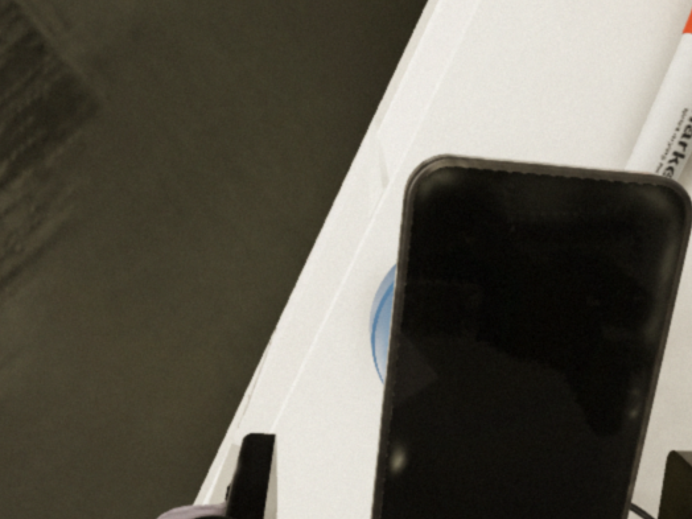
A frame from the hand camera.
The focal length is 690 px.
Please say whether the point at (616, 362) lies to the right of the robot's hand. (yes/no) Answer: yes
sideways offset the point at (667, 384) vs gripper
[inches] Roughly is fine. Use signs: + is right. Answer: 4
how far ahead along the gripper direction is the point at (667, 384)
[inches] Roughly is fine. Answer: 4
